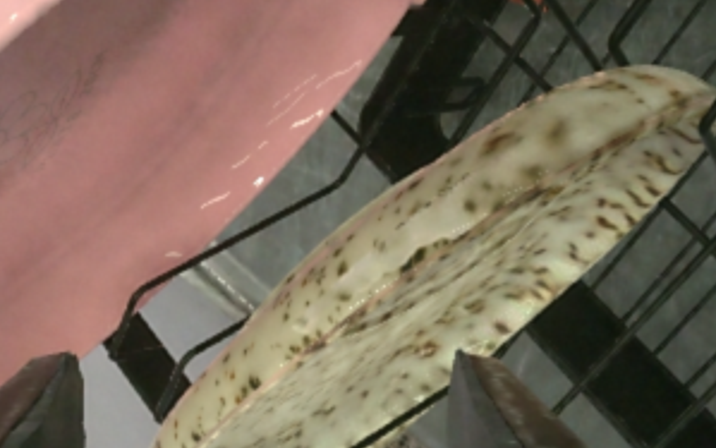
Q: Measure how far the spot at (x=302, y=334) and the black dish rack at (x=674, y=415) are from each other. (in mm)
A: approximately 303 mm
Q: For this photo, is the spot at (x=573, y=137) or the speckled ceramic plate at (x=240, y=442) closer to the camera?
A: the spot at (x=573, y=137)
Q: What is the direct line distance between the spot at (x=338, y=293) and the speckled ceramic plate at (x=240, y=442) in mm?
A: approximately 104 mm
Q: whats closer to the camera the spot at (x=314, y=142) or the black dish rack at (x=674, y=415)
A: the black dish rack at (x=674, y=415)
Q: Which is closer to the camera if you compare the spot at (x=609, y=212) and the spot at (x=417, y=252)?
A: the spot at (x=417, y=252)
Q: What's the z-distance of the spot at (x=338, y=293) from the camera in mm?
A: approximately 215 mm
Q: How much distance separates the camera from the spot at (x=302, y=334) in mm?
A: approximately 218 mm
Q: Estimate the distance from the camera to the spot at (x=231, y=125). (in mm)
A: approximately 340 mm
